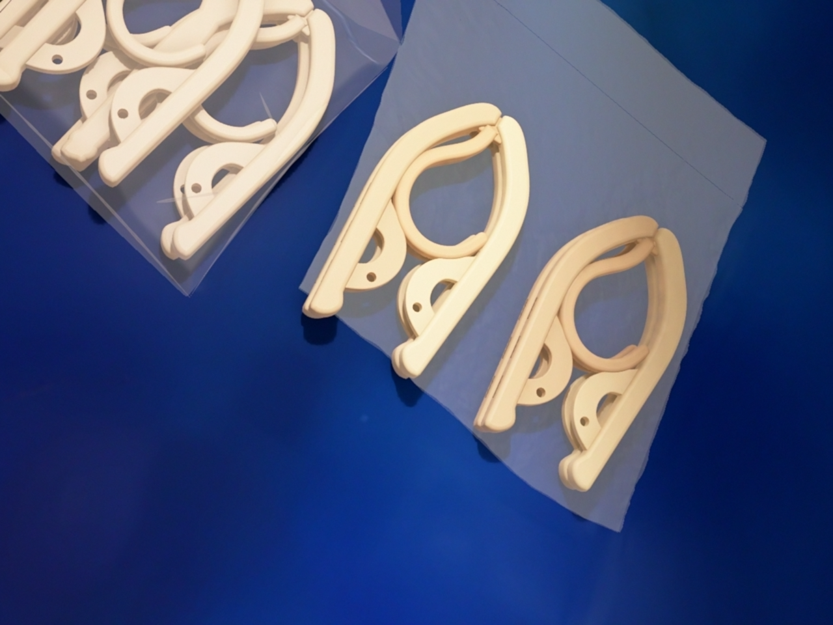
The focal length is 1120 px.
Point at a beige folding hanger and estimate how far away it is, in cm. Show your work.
Position in the image: (362, 228)
Endpoints: (368, 187), (495, 270)
Size in pixels = √((495 - 368)² + (270 - 187)²) = 152 px
Real size ≈ 6.7 cm
Depth = focal length · real size / size in pixels = 1120 · 6.7 / 152 = 49.4 cm
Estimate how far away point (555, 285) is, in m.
0.503
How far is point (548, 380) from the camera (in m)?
0.496
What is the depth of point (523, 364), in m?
0.491
